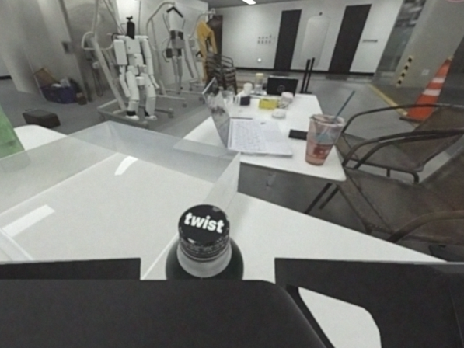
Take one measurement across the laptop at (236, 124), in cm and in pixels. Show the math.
True size ≈ 32.5 cm
Edge pixels: (206, 103), (281, 156)
Size in the image = sqrt((281 - 206)^2 + (156 - 103)^2) = 92 px
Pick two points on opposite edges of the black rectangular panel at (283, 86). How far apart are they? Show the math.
True size ≈ 23.0 cm
Edge pixels: (266, 85), (297, 87)
Size in the image = sqrt((297 - 266)^2 + (87 - 85)^2) = 31 px
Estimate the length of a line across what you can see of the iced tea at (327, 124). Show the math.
True size ≈ 10.0 cm
Edge pixels: (310, 115), (340, 132)
Size in the image = sqrt((340 - 310)^2 + (132 - 115)^2) = 34 px
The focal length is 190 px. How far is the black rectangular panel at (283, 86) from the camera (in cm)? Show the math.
Depth = focal length * true size / size in the image = 190 * 23.0 / 31 = 141.0 cm
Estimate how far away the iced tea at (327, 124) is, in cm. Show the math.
Depth = focal length * true size / size in the image = 190 * 10.0 / 34 = 55.9 cm
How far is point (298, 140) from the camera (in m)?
0.80
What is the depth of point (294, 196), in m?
1.48
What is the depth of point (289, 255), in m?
0.25
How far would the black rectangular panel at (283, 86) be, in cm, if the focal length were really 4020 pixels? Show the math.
Depth = focal length * true size / size in the image = 4020 * 23.0 / 31 = 2982.6 cm
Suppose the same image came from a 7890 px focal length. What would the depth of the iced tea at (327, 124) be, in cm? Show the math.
Depth = focal length * true size / size in the image = 7890 * 10.0 / 34 = 2320.6 cm
